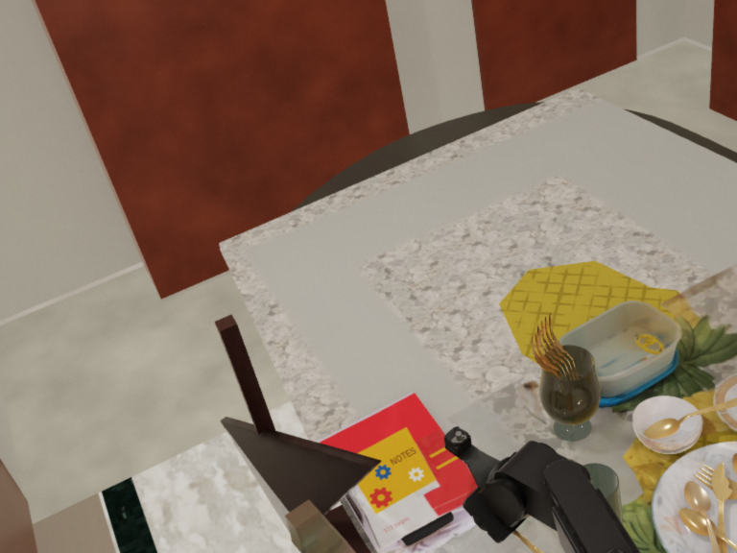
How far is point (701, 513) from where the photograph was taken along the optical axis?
1.211 m

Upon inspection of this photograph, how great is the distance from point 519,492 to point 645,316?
61.3cm

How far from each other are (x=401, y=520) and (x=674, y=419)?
0.439m

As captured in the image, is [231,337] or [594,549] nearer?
[594,549]

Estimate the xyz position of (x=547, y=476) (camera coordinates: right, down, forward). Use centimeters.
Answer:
(19.6, 21.9, 96.9)

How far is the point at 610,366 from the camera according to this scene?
1.462 metres

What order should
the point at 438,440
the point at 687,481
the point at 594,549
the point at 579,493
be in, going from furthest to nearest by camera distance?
the point at 438,440, the point at 687,481, the point at 579,493, the point at 594,549

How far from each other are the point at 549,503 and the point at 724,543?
1.186ft

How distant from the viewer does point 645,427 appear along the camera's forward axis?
4.465 ft

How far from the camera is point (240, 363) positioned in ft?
4.756

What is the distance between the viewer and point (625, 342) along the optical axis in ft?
4.919

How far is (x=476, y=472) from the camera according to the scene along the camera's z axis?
3.619ft

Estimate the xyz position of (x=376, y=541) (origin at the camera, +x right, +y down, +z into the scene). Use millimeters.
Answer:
(12, 379, 1265)

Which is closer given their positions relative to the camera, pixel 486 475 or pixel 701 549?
pixel 486 475

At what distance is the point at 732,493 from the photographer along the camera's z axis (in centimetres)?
123.5

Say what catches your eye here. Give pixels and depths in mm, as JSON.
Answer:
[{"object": "dark wooden chair", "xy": [304, 484], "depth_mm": 1213}, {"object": "gold butter knife", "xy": [720, 487], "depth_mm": 1241}, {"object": "plastic container", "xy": [666, 370], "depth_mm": 1441}, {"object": "rose gold spoon", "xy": [700, 502], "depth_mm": 1239}]

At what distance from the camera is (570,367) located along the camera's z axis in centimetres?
133.8

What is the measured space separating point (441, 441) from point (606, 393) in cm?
27.6
